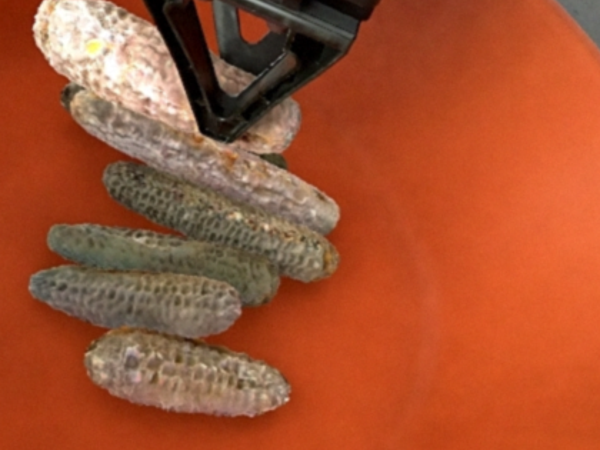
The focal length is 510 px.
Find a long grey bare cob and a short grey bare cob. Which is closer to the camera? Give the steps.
Long grey bare cob: pixel (125, 180), depth ≈ 25.2 cm
Short grey bare cob: pixel (156, 310), depth ≈ 21.6 cm
Depths: 21.6 < 25.2
Closer to the camera: short grey bare cob
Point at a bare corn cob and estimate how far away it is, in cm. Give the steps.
Location: (153, 360)
Edges: (84, 355), (288, 394)
Span in the image = √((288 − 84)² + (394 − 355)²) = 208 px
True span ≈ 8.7 cm
Depth = focal length × true span ÷ span in the image = 510 × 8.7 ÷ 208 = 21.3 cm
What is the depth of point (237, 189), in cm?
26.7
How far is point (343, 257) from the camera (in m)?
0.31
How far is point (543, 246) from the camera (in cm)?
25.5
